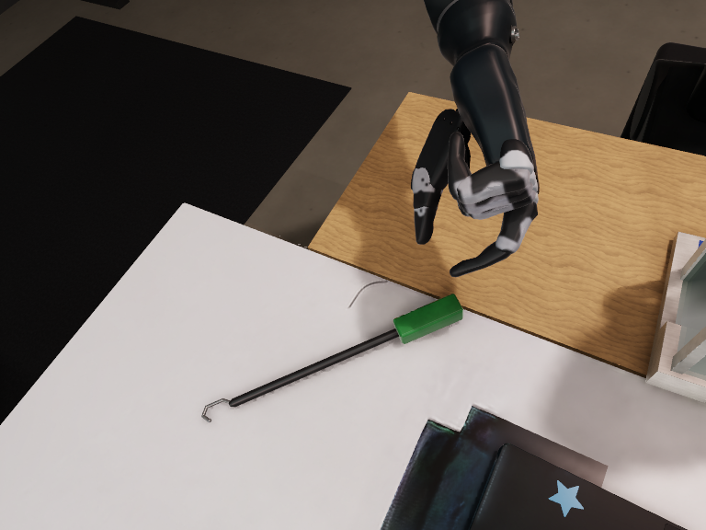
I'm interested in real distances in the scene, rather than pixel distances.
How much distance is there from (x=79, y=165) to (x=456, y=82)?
1832 millimetres

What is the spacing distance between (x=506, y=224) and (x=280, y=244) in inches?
10.08

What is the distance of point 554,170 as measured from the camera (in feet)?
1.663

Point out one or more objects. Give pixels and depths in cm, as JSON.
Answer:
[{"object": "hook", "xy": [441, 309], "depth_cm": 42.2}]

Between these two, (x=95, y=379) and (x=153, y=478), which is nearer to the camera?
(x=153, y=478)

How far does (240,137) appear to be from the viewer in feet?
5.620

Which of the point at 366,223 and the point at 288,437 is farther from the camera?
the point at 366,223

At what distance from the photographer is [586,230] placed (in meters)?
0.464

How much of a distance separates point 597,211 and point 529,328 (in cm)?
14.6

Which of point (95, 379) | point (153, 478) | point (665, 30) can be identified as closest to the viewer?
point (153, 478)

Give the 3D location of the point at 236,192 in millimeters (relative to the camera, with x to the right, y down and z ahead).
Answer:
(-377, -234, 1577)

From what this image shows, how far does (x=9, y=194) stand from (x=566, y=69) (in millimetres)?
2000

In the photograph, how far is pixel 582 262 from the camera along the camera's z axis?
447 millimetres

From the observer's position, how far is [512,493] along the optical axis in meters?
0.347

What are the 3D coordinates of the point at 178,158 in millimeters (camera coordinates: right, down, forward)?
(-611, -372, 1707)

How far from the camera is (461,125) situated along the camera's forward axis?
0.351 meters

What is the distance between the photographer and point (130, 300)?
0.508m

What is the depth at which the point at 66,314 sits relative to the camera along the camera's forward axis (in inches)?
56.34
